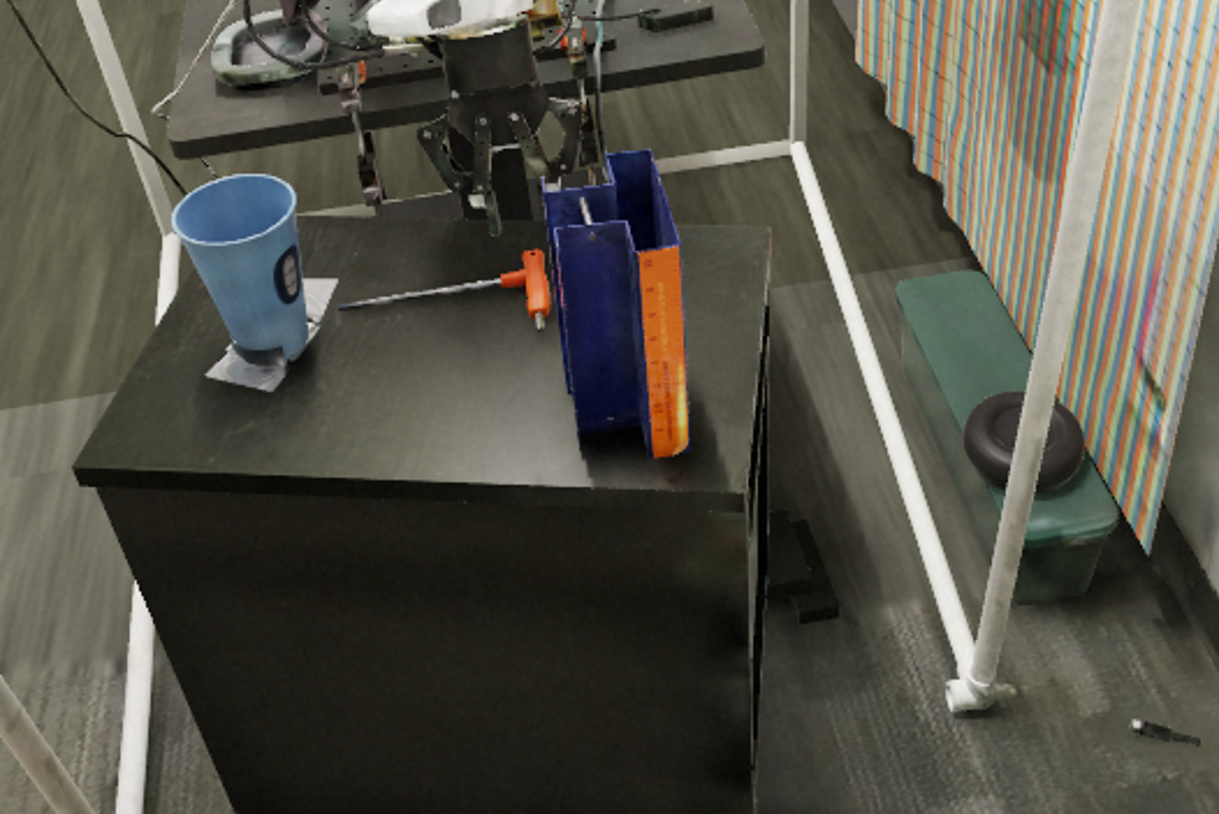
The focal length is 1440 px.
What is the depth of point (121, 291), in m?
2.786
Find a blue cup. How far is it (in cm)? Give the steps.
Location: (260, 221)
Endpoints: (230, 176), (247, 350)
Span in the image = √((247 − 230)² + (350 − 176)²) = 175 px
Real span ≈ 13.6 cm
Depth = focal length × real span / span in the image = 1440 × 13.6 / 175 = 111.9 cm
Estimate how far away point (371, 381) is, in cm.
112.4
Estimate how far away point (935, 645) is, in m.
2.085
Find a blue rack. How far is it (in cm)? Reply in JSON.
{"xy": [610, 274], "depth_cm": 98.5}
